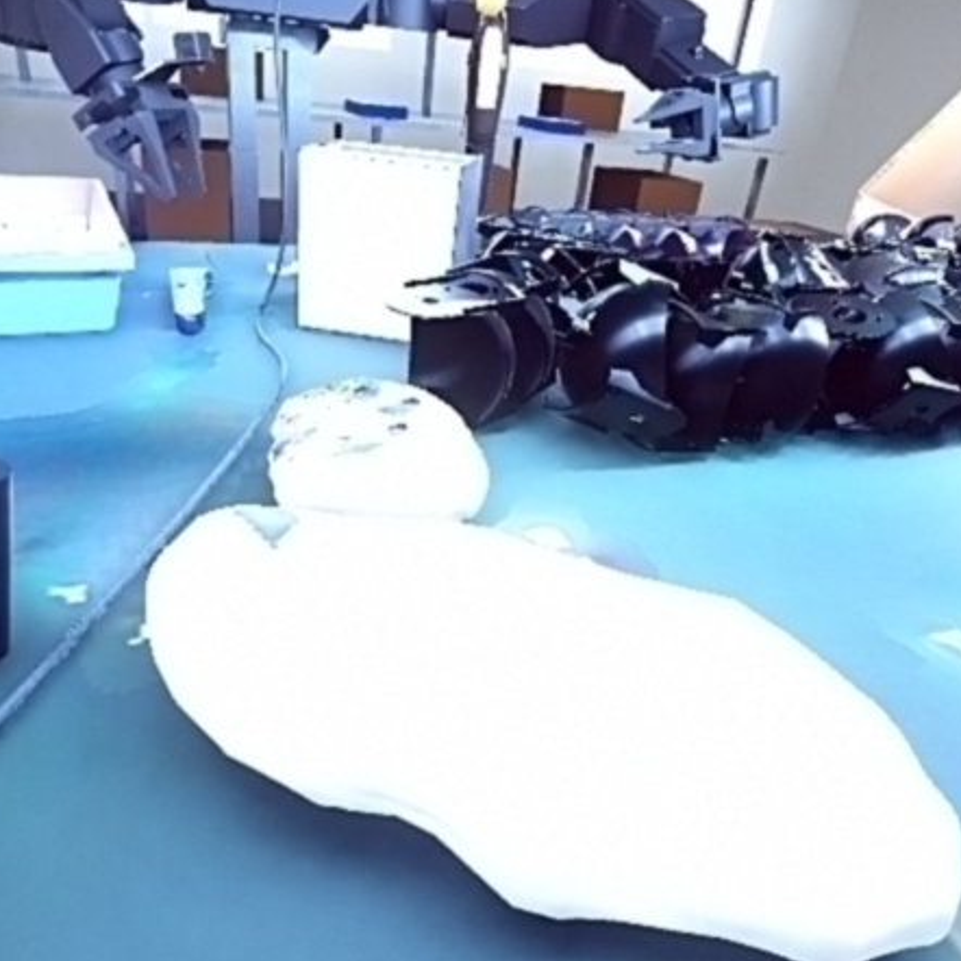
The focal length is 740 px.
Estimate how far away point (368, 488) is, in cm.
29.6
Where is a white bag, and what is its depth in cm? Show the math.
Position in the image: (301, 620)
Opposite edges: (506, 901), (603, 567)
Size in pixels = sqrt((603 - 506)^2 + (901 - 567)^2) = 348 px
Physical size ≈ 10.9 cm
Depth = focal length * physical size / size in pixels = 740 * 10.9 / 348 = 23.2 cm
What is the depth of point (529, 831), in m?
0.181
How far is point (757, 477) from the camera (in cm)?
45.5
